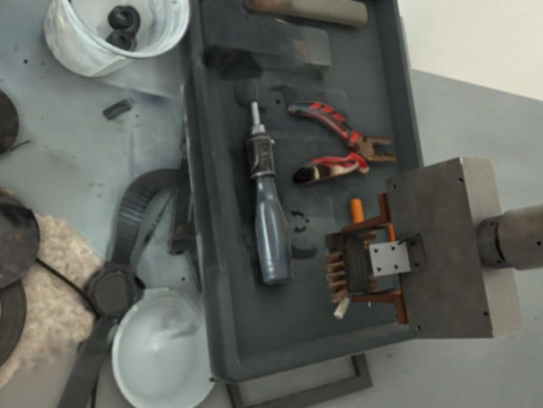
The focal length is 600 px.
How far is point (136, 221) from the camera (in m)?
0.574
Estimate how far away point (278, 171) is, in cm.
63.7
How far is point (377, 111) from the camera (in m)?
0.754
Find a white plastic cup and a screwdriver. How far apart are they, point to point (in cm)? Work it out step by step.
White plastic cup: at (179, 376), depth ≈ 58.6 cm
Screwdriver: at (273, 269), depth ≈ 57.5 cm
Gap in the image plane ≈ 14.0 cm
Depth gap = 58.6 - 57.5 = 1.1 cm
Total distance = √(gap in the image plane² + depth gap²) = √(14.0² + 1.1²) = 14.0 cm
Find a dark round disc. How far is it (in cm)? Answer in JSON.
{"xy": [2, 231], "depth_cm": 50.5}
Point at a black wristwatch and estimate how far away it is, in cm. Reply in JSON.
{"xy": [114, 287], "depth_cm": 55.2}
